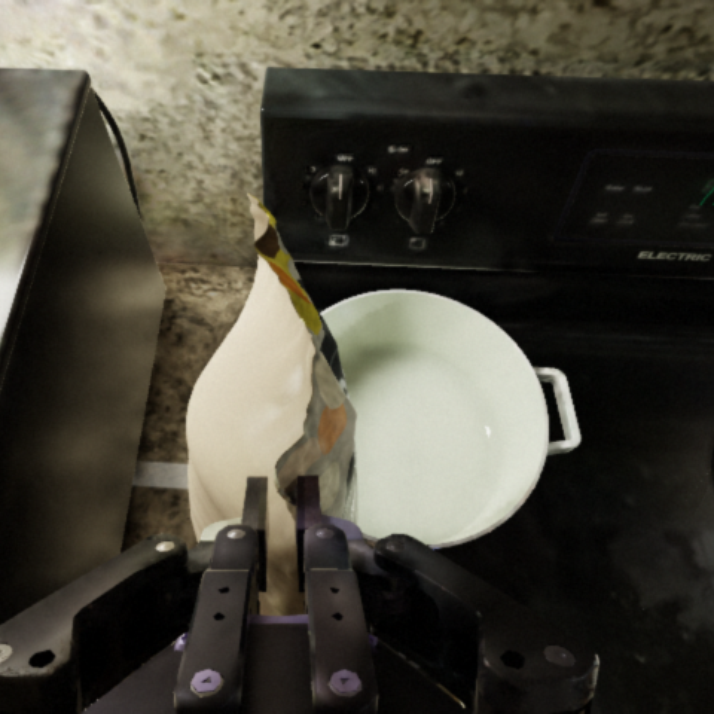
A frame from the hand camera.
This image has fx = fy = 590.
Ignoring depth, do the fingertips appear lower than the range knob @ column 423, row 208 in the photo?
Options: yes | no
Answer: yes
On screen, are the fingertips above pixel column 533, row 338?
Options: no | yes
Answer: no
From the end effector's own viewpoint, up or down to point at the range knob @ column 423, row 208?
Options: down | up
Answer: up
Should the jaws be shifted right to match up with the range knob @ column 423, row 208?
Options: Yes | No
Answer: Yes
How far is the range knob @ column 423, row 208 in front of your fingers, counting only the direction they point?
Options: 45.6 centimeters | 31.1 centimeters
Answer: 31.1 centimeters
